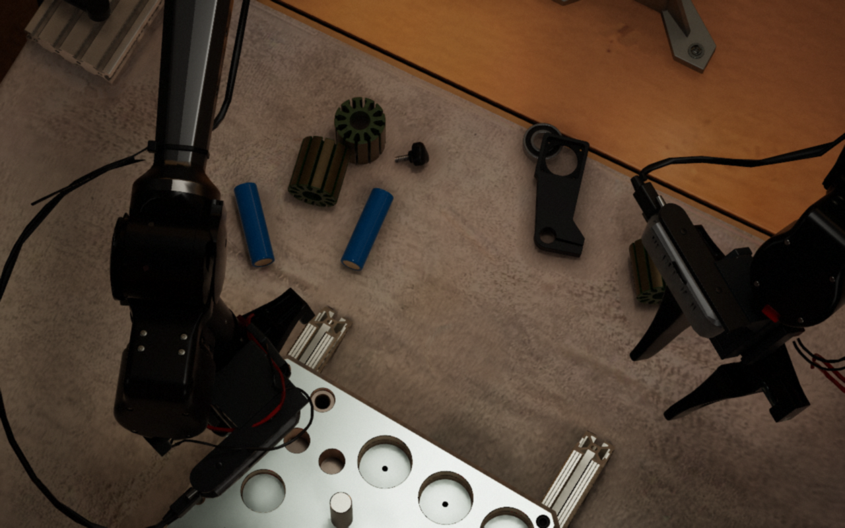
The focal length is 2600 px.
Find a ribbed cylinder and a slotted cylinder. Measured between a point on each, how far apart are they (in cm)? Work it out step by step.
Ribbed cylinder: at (320, 177), depth ≈ 200.8 cm
Slotted cylinder: at (362, 140), depth ≈ 201.5 cm
Gap across the image ≈ 4.3 cm
Depth gap = 201.5 − 200.8 = 0.7 cm
Distance = √(gap across the image² + depth gap²) = √(4.3² + 0.7²) = 4.4 cm
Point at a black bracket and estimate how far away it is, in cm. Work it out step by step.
Position in the image: (558, 194)
Opposite edges: (557, 253), (562, 136)
Span in pixels = √((562 − 557)² + (253 − 136)²) = 117 px
Actual span ≈ 9.5 cm
Depth = focal length × actual span ÷ span in pixels = 2600 × 9.5 ÷ 117 = 211.1 cm
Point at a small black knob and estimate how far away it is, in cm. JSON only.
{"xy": [422, 158], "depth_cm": 203.8}
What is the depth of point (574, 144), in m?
2.05
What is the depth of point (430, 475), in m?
1.90
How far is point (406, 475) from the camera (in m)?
1.92
